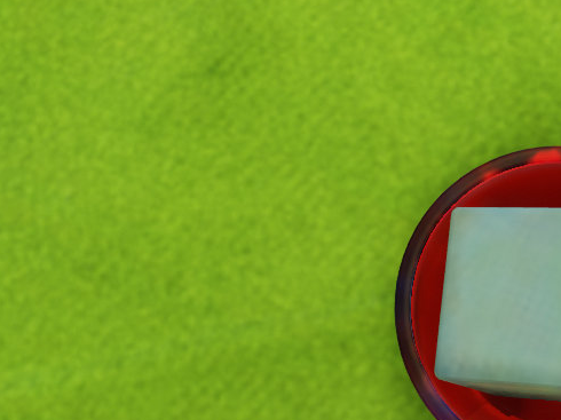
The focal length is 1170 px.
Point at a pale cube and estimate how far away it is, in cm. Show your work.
Location: (558, 338)
Endpoints: (537, 399), (553, 208)
Size in pixels = √((553 − 537)² + (399 − 208)²) = 192 px
Real size ≈ 2.7 cm
Depth = focal length × real size ÷ size in pixels = 1170 × 2.7 ÷ 192 = 16.5 cm
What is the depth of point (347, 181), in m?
0.20
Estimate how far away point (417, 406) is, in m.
0.19
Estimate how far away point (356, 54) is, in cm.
20.8
